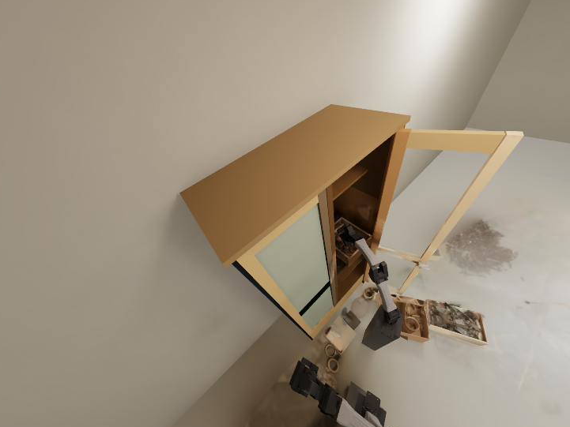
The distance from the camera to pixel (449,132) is 680 millimeters.
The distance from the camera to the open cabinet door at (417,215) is 1054 millimeters.
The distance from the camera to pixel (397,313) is 1041 millimeters.
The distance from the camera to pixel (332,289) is 1521 millimeters.
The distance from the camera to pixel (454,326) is 1813 millimeters.
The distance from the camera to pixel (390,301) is 1034 millimeters.
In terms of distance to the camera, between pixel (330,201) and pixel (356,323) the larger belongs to pixel (356,323).
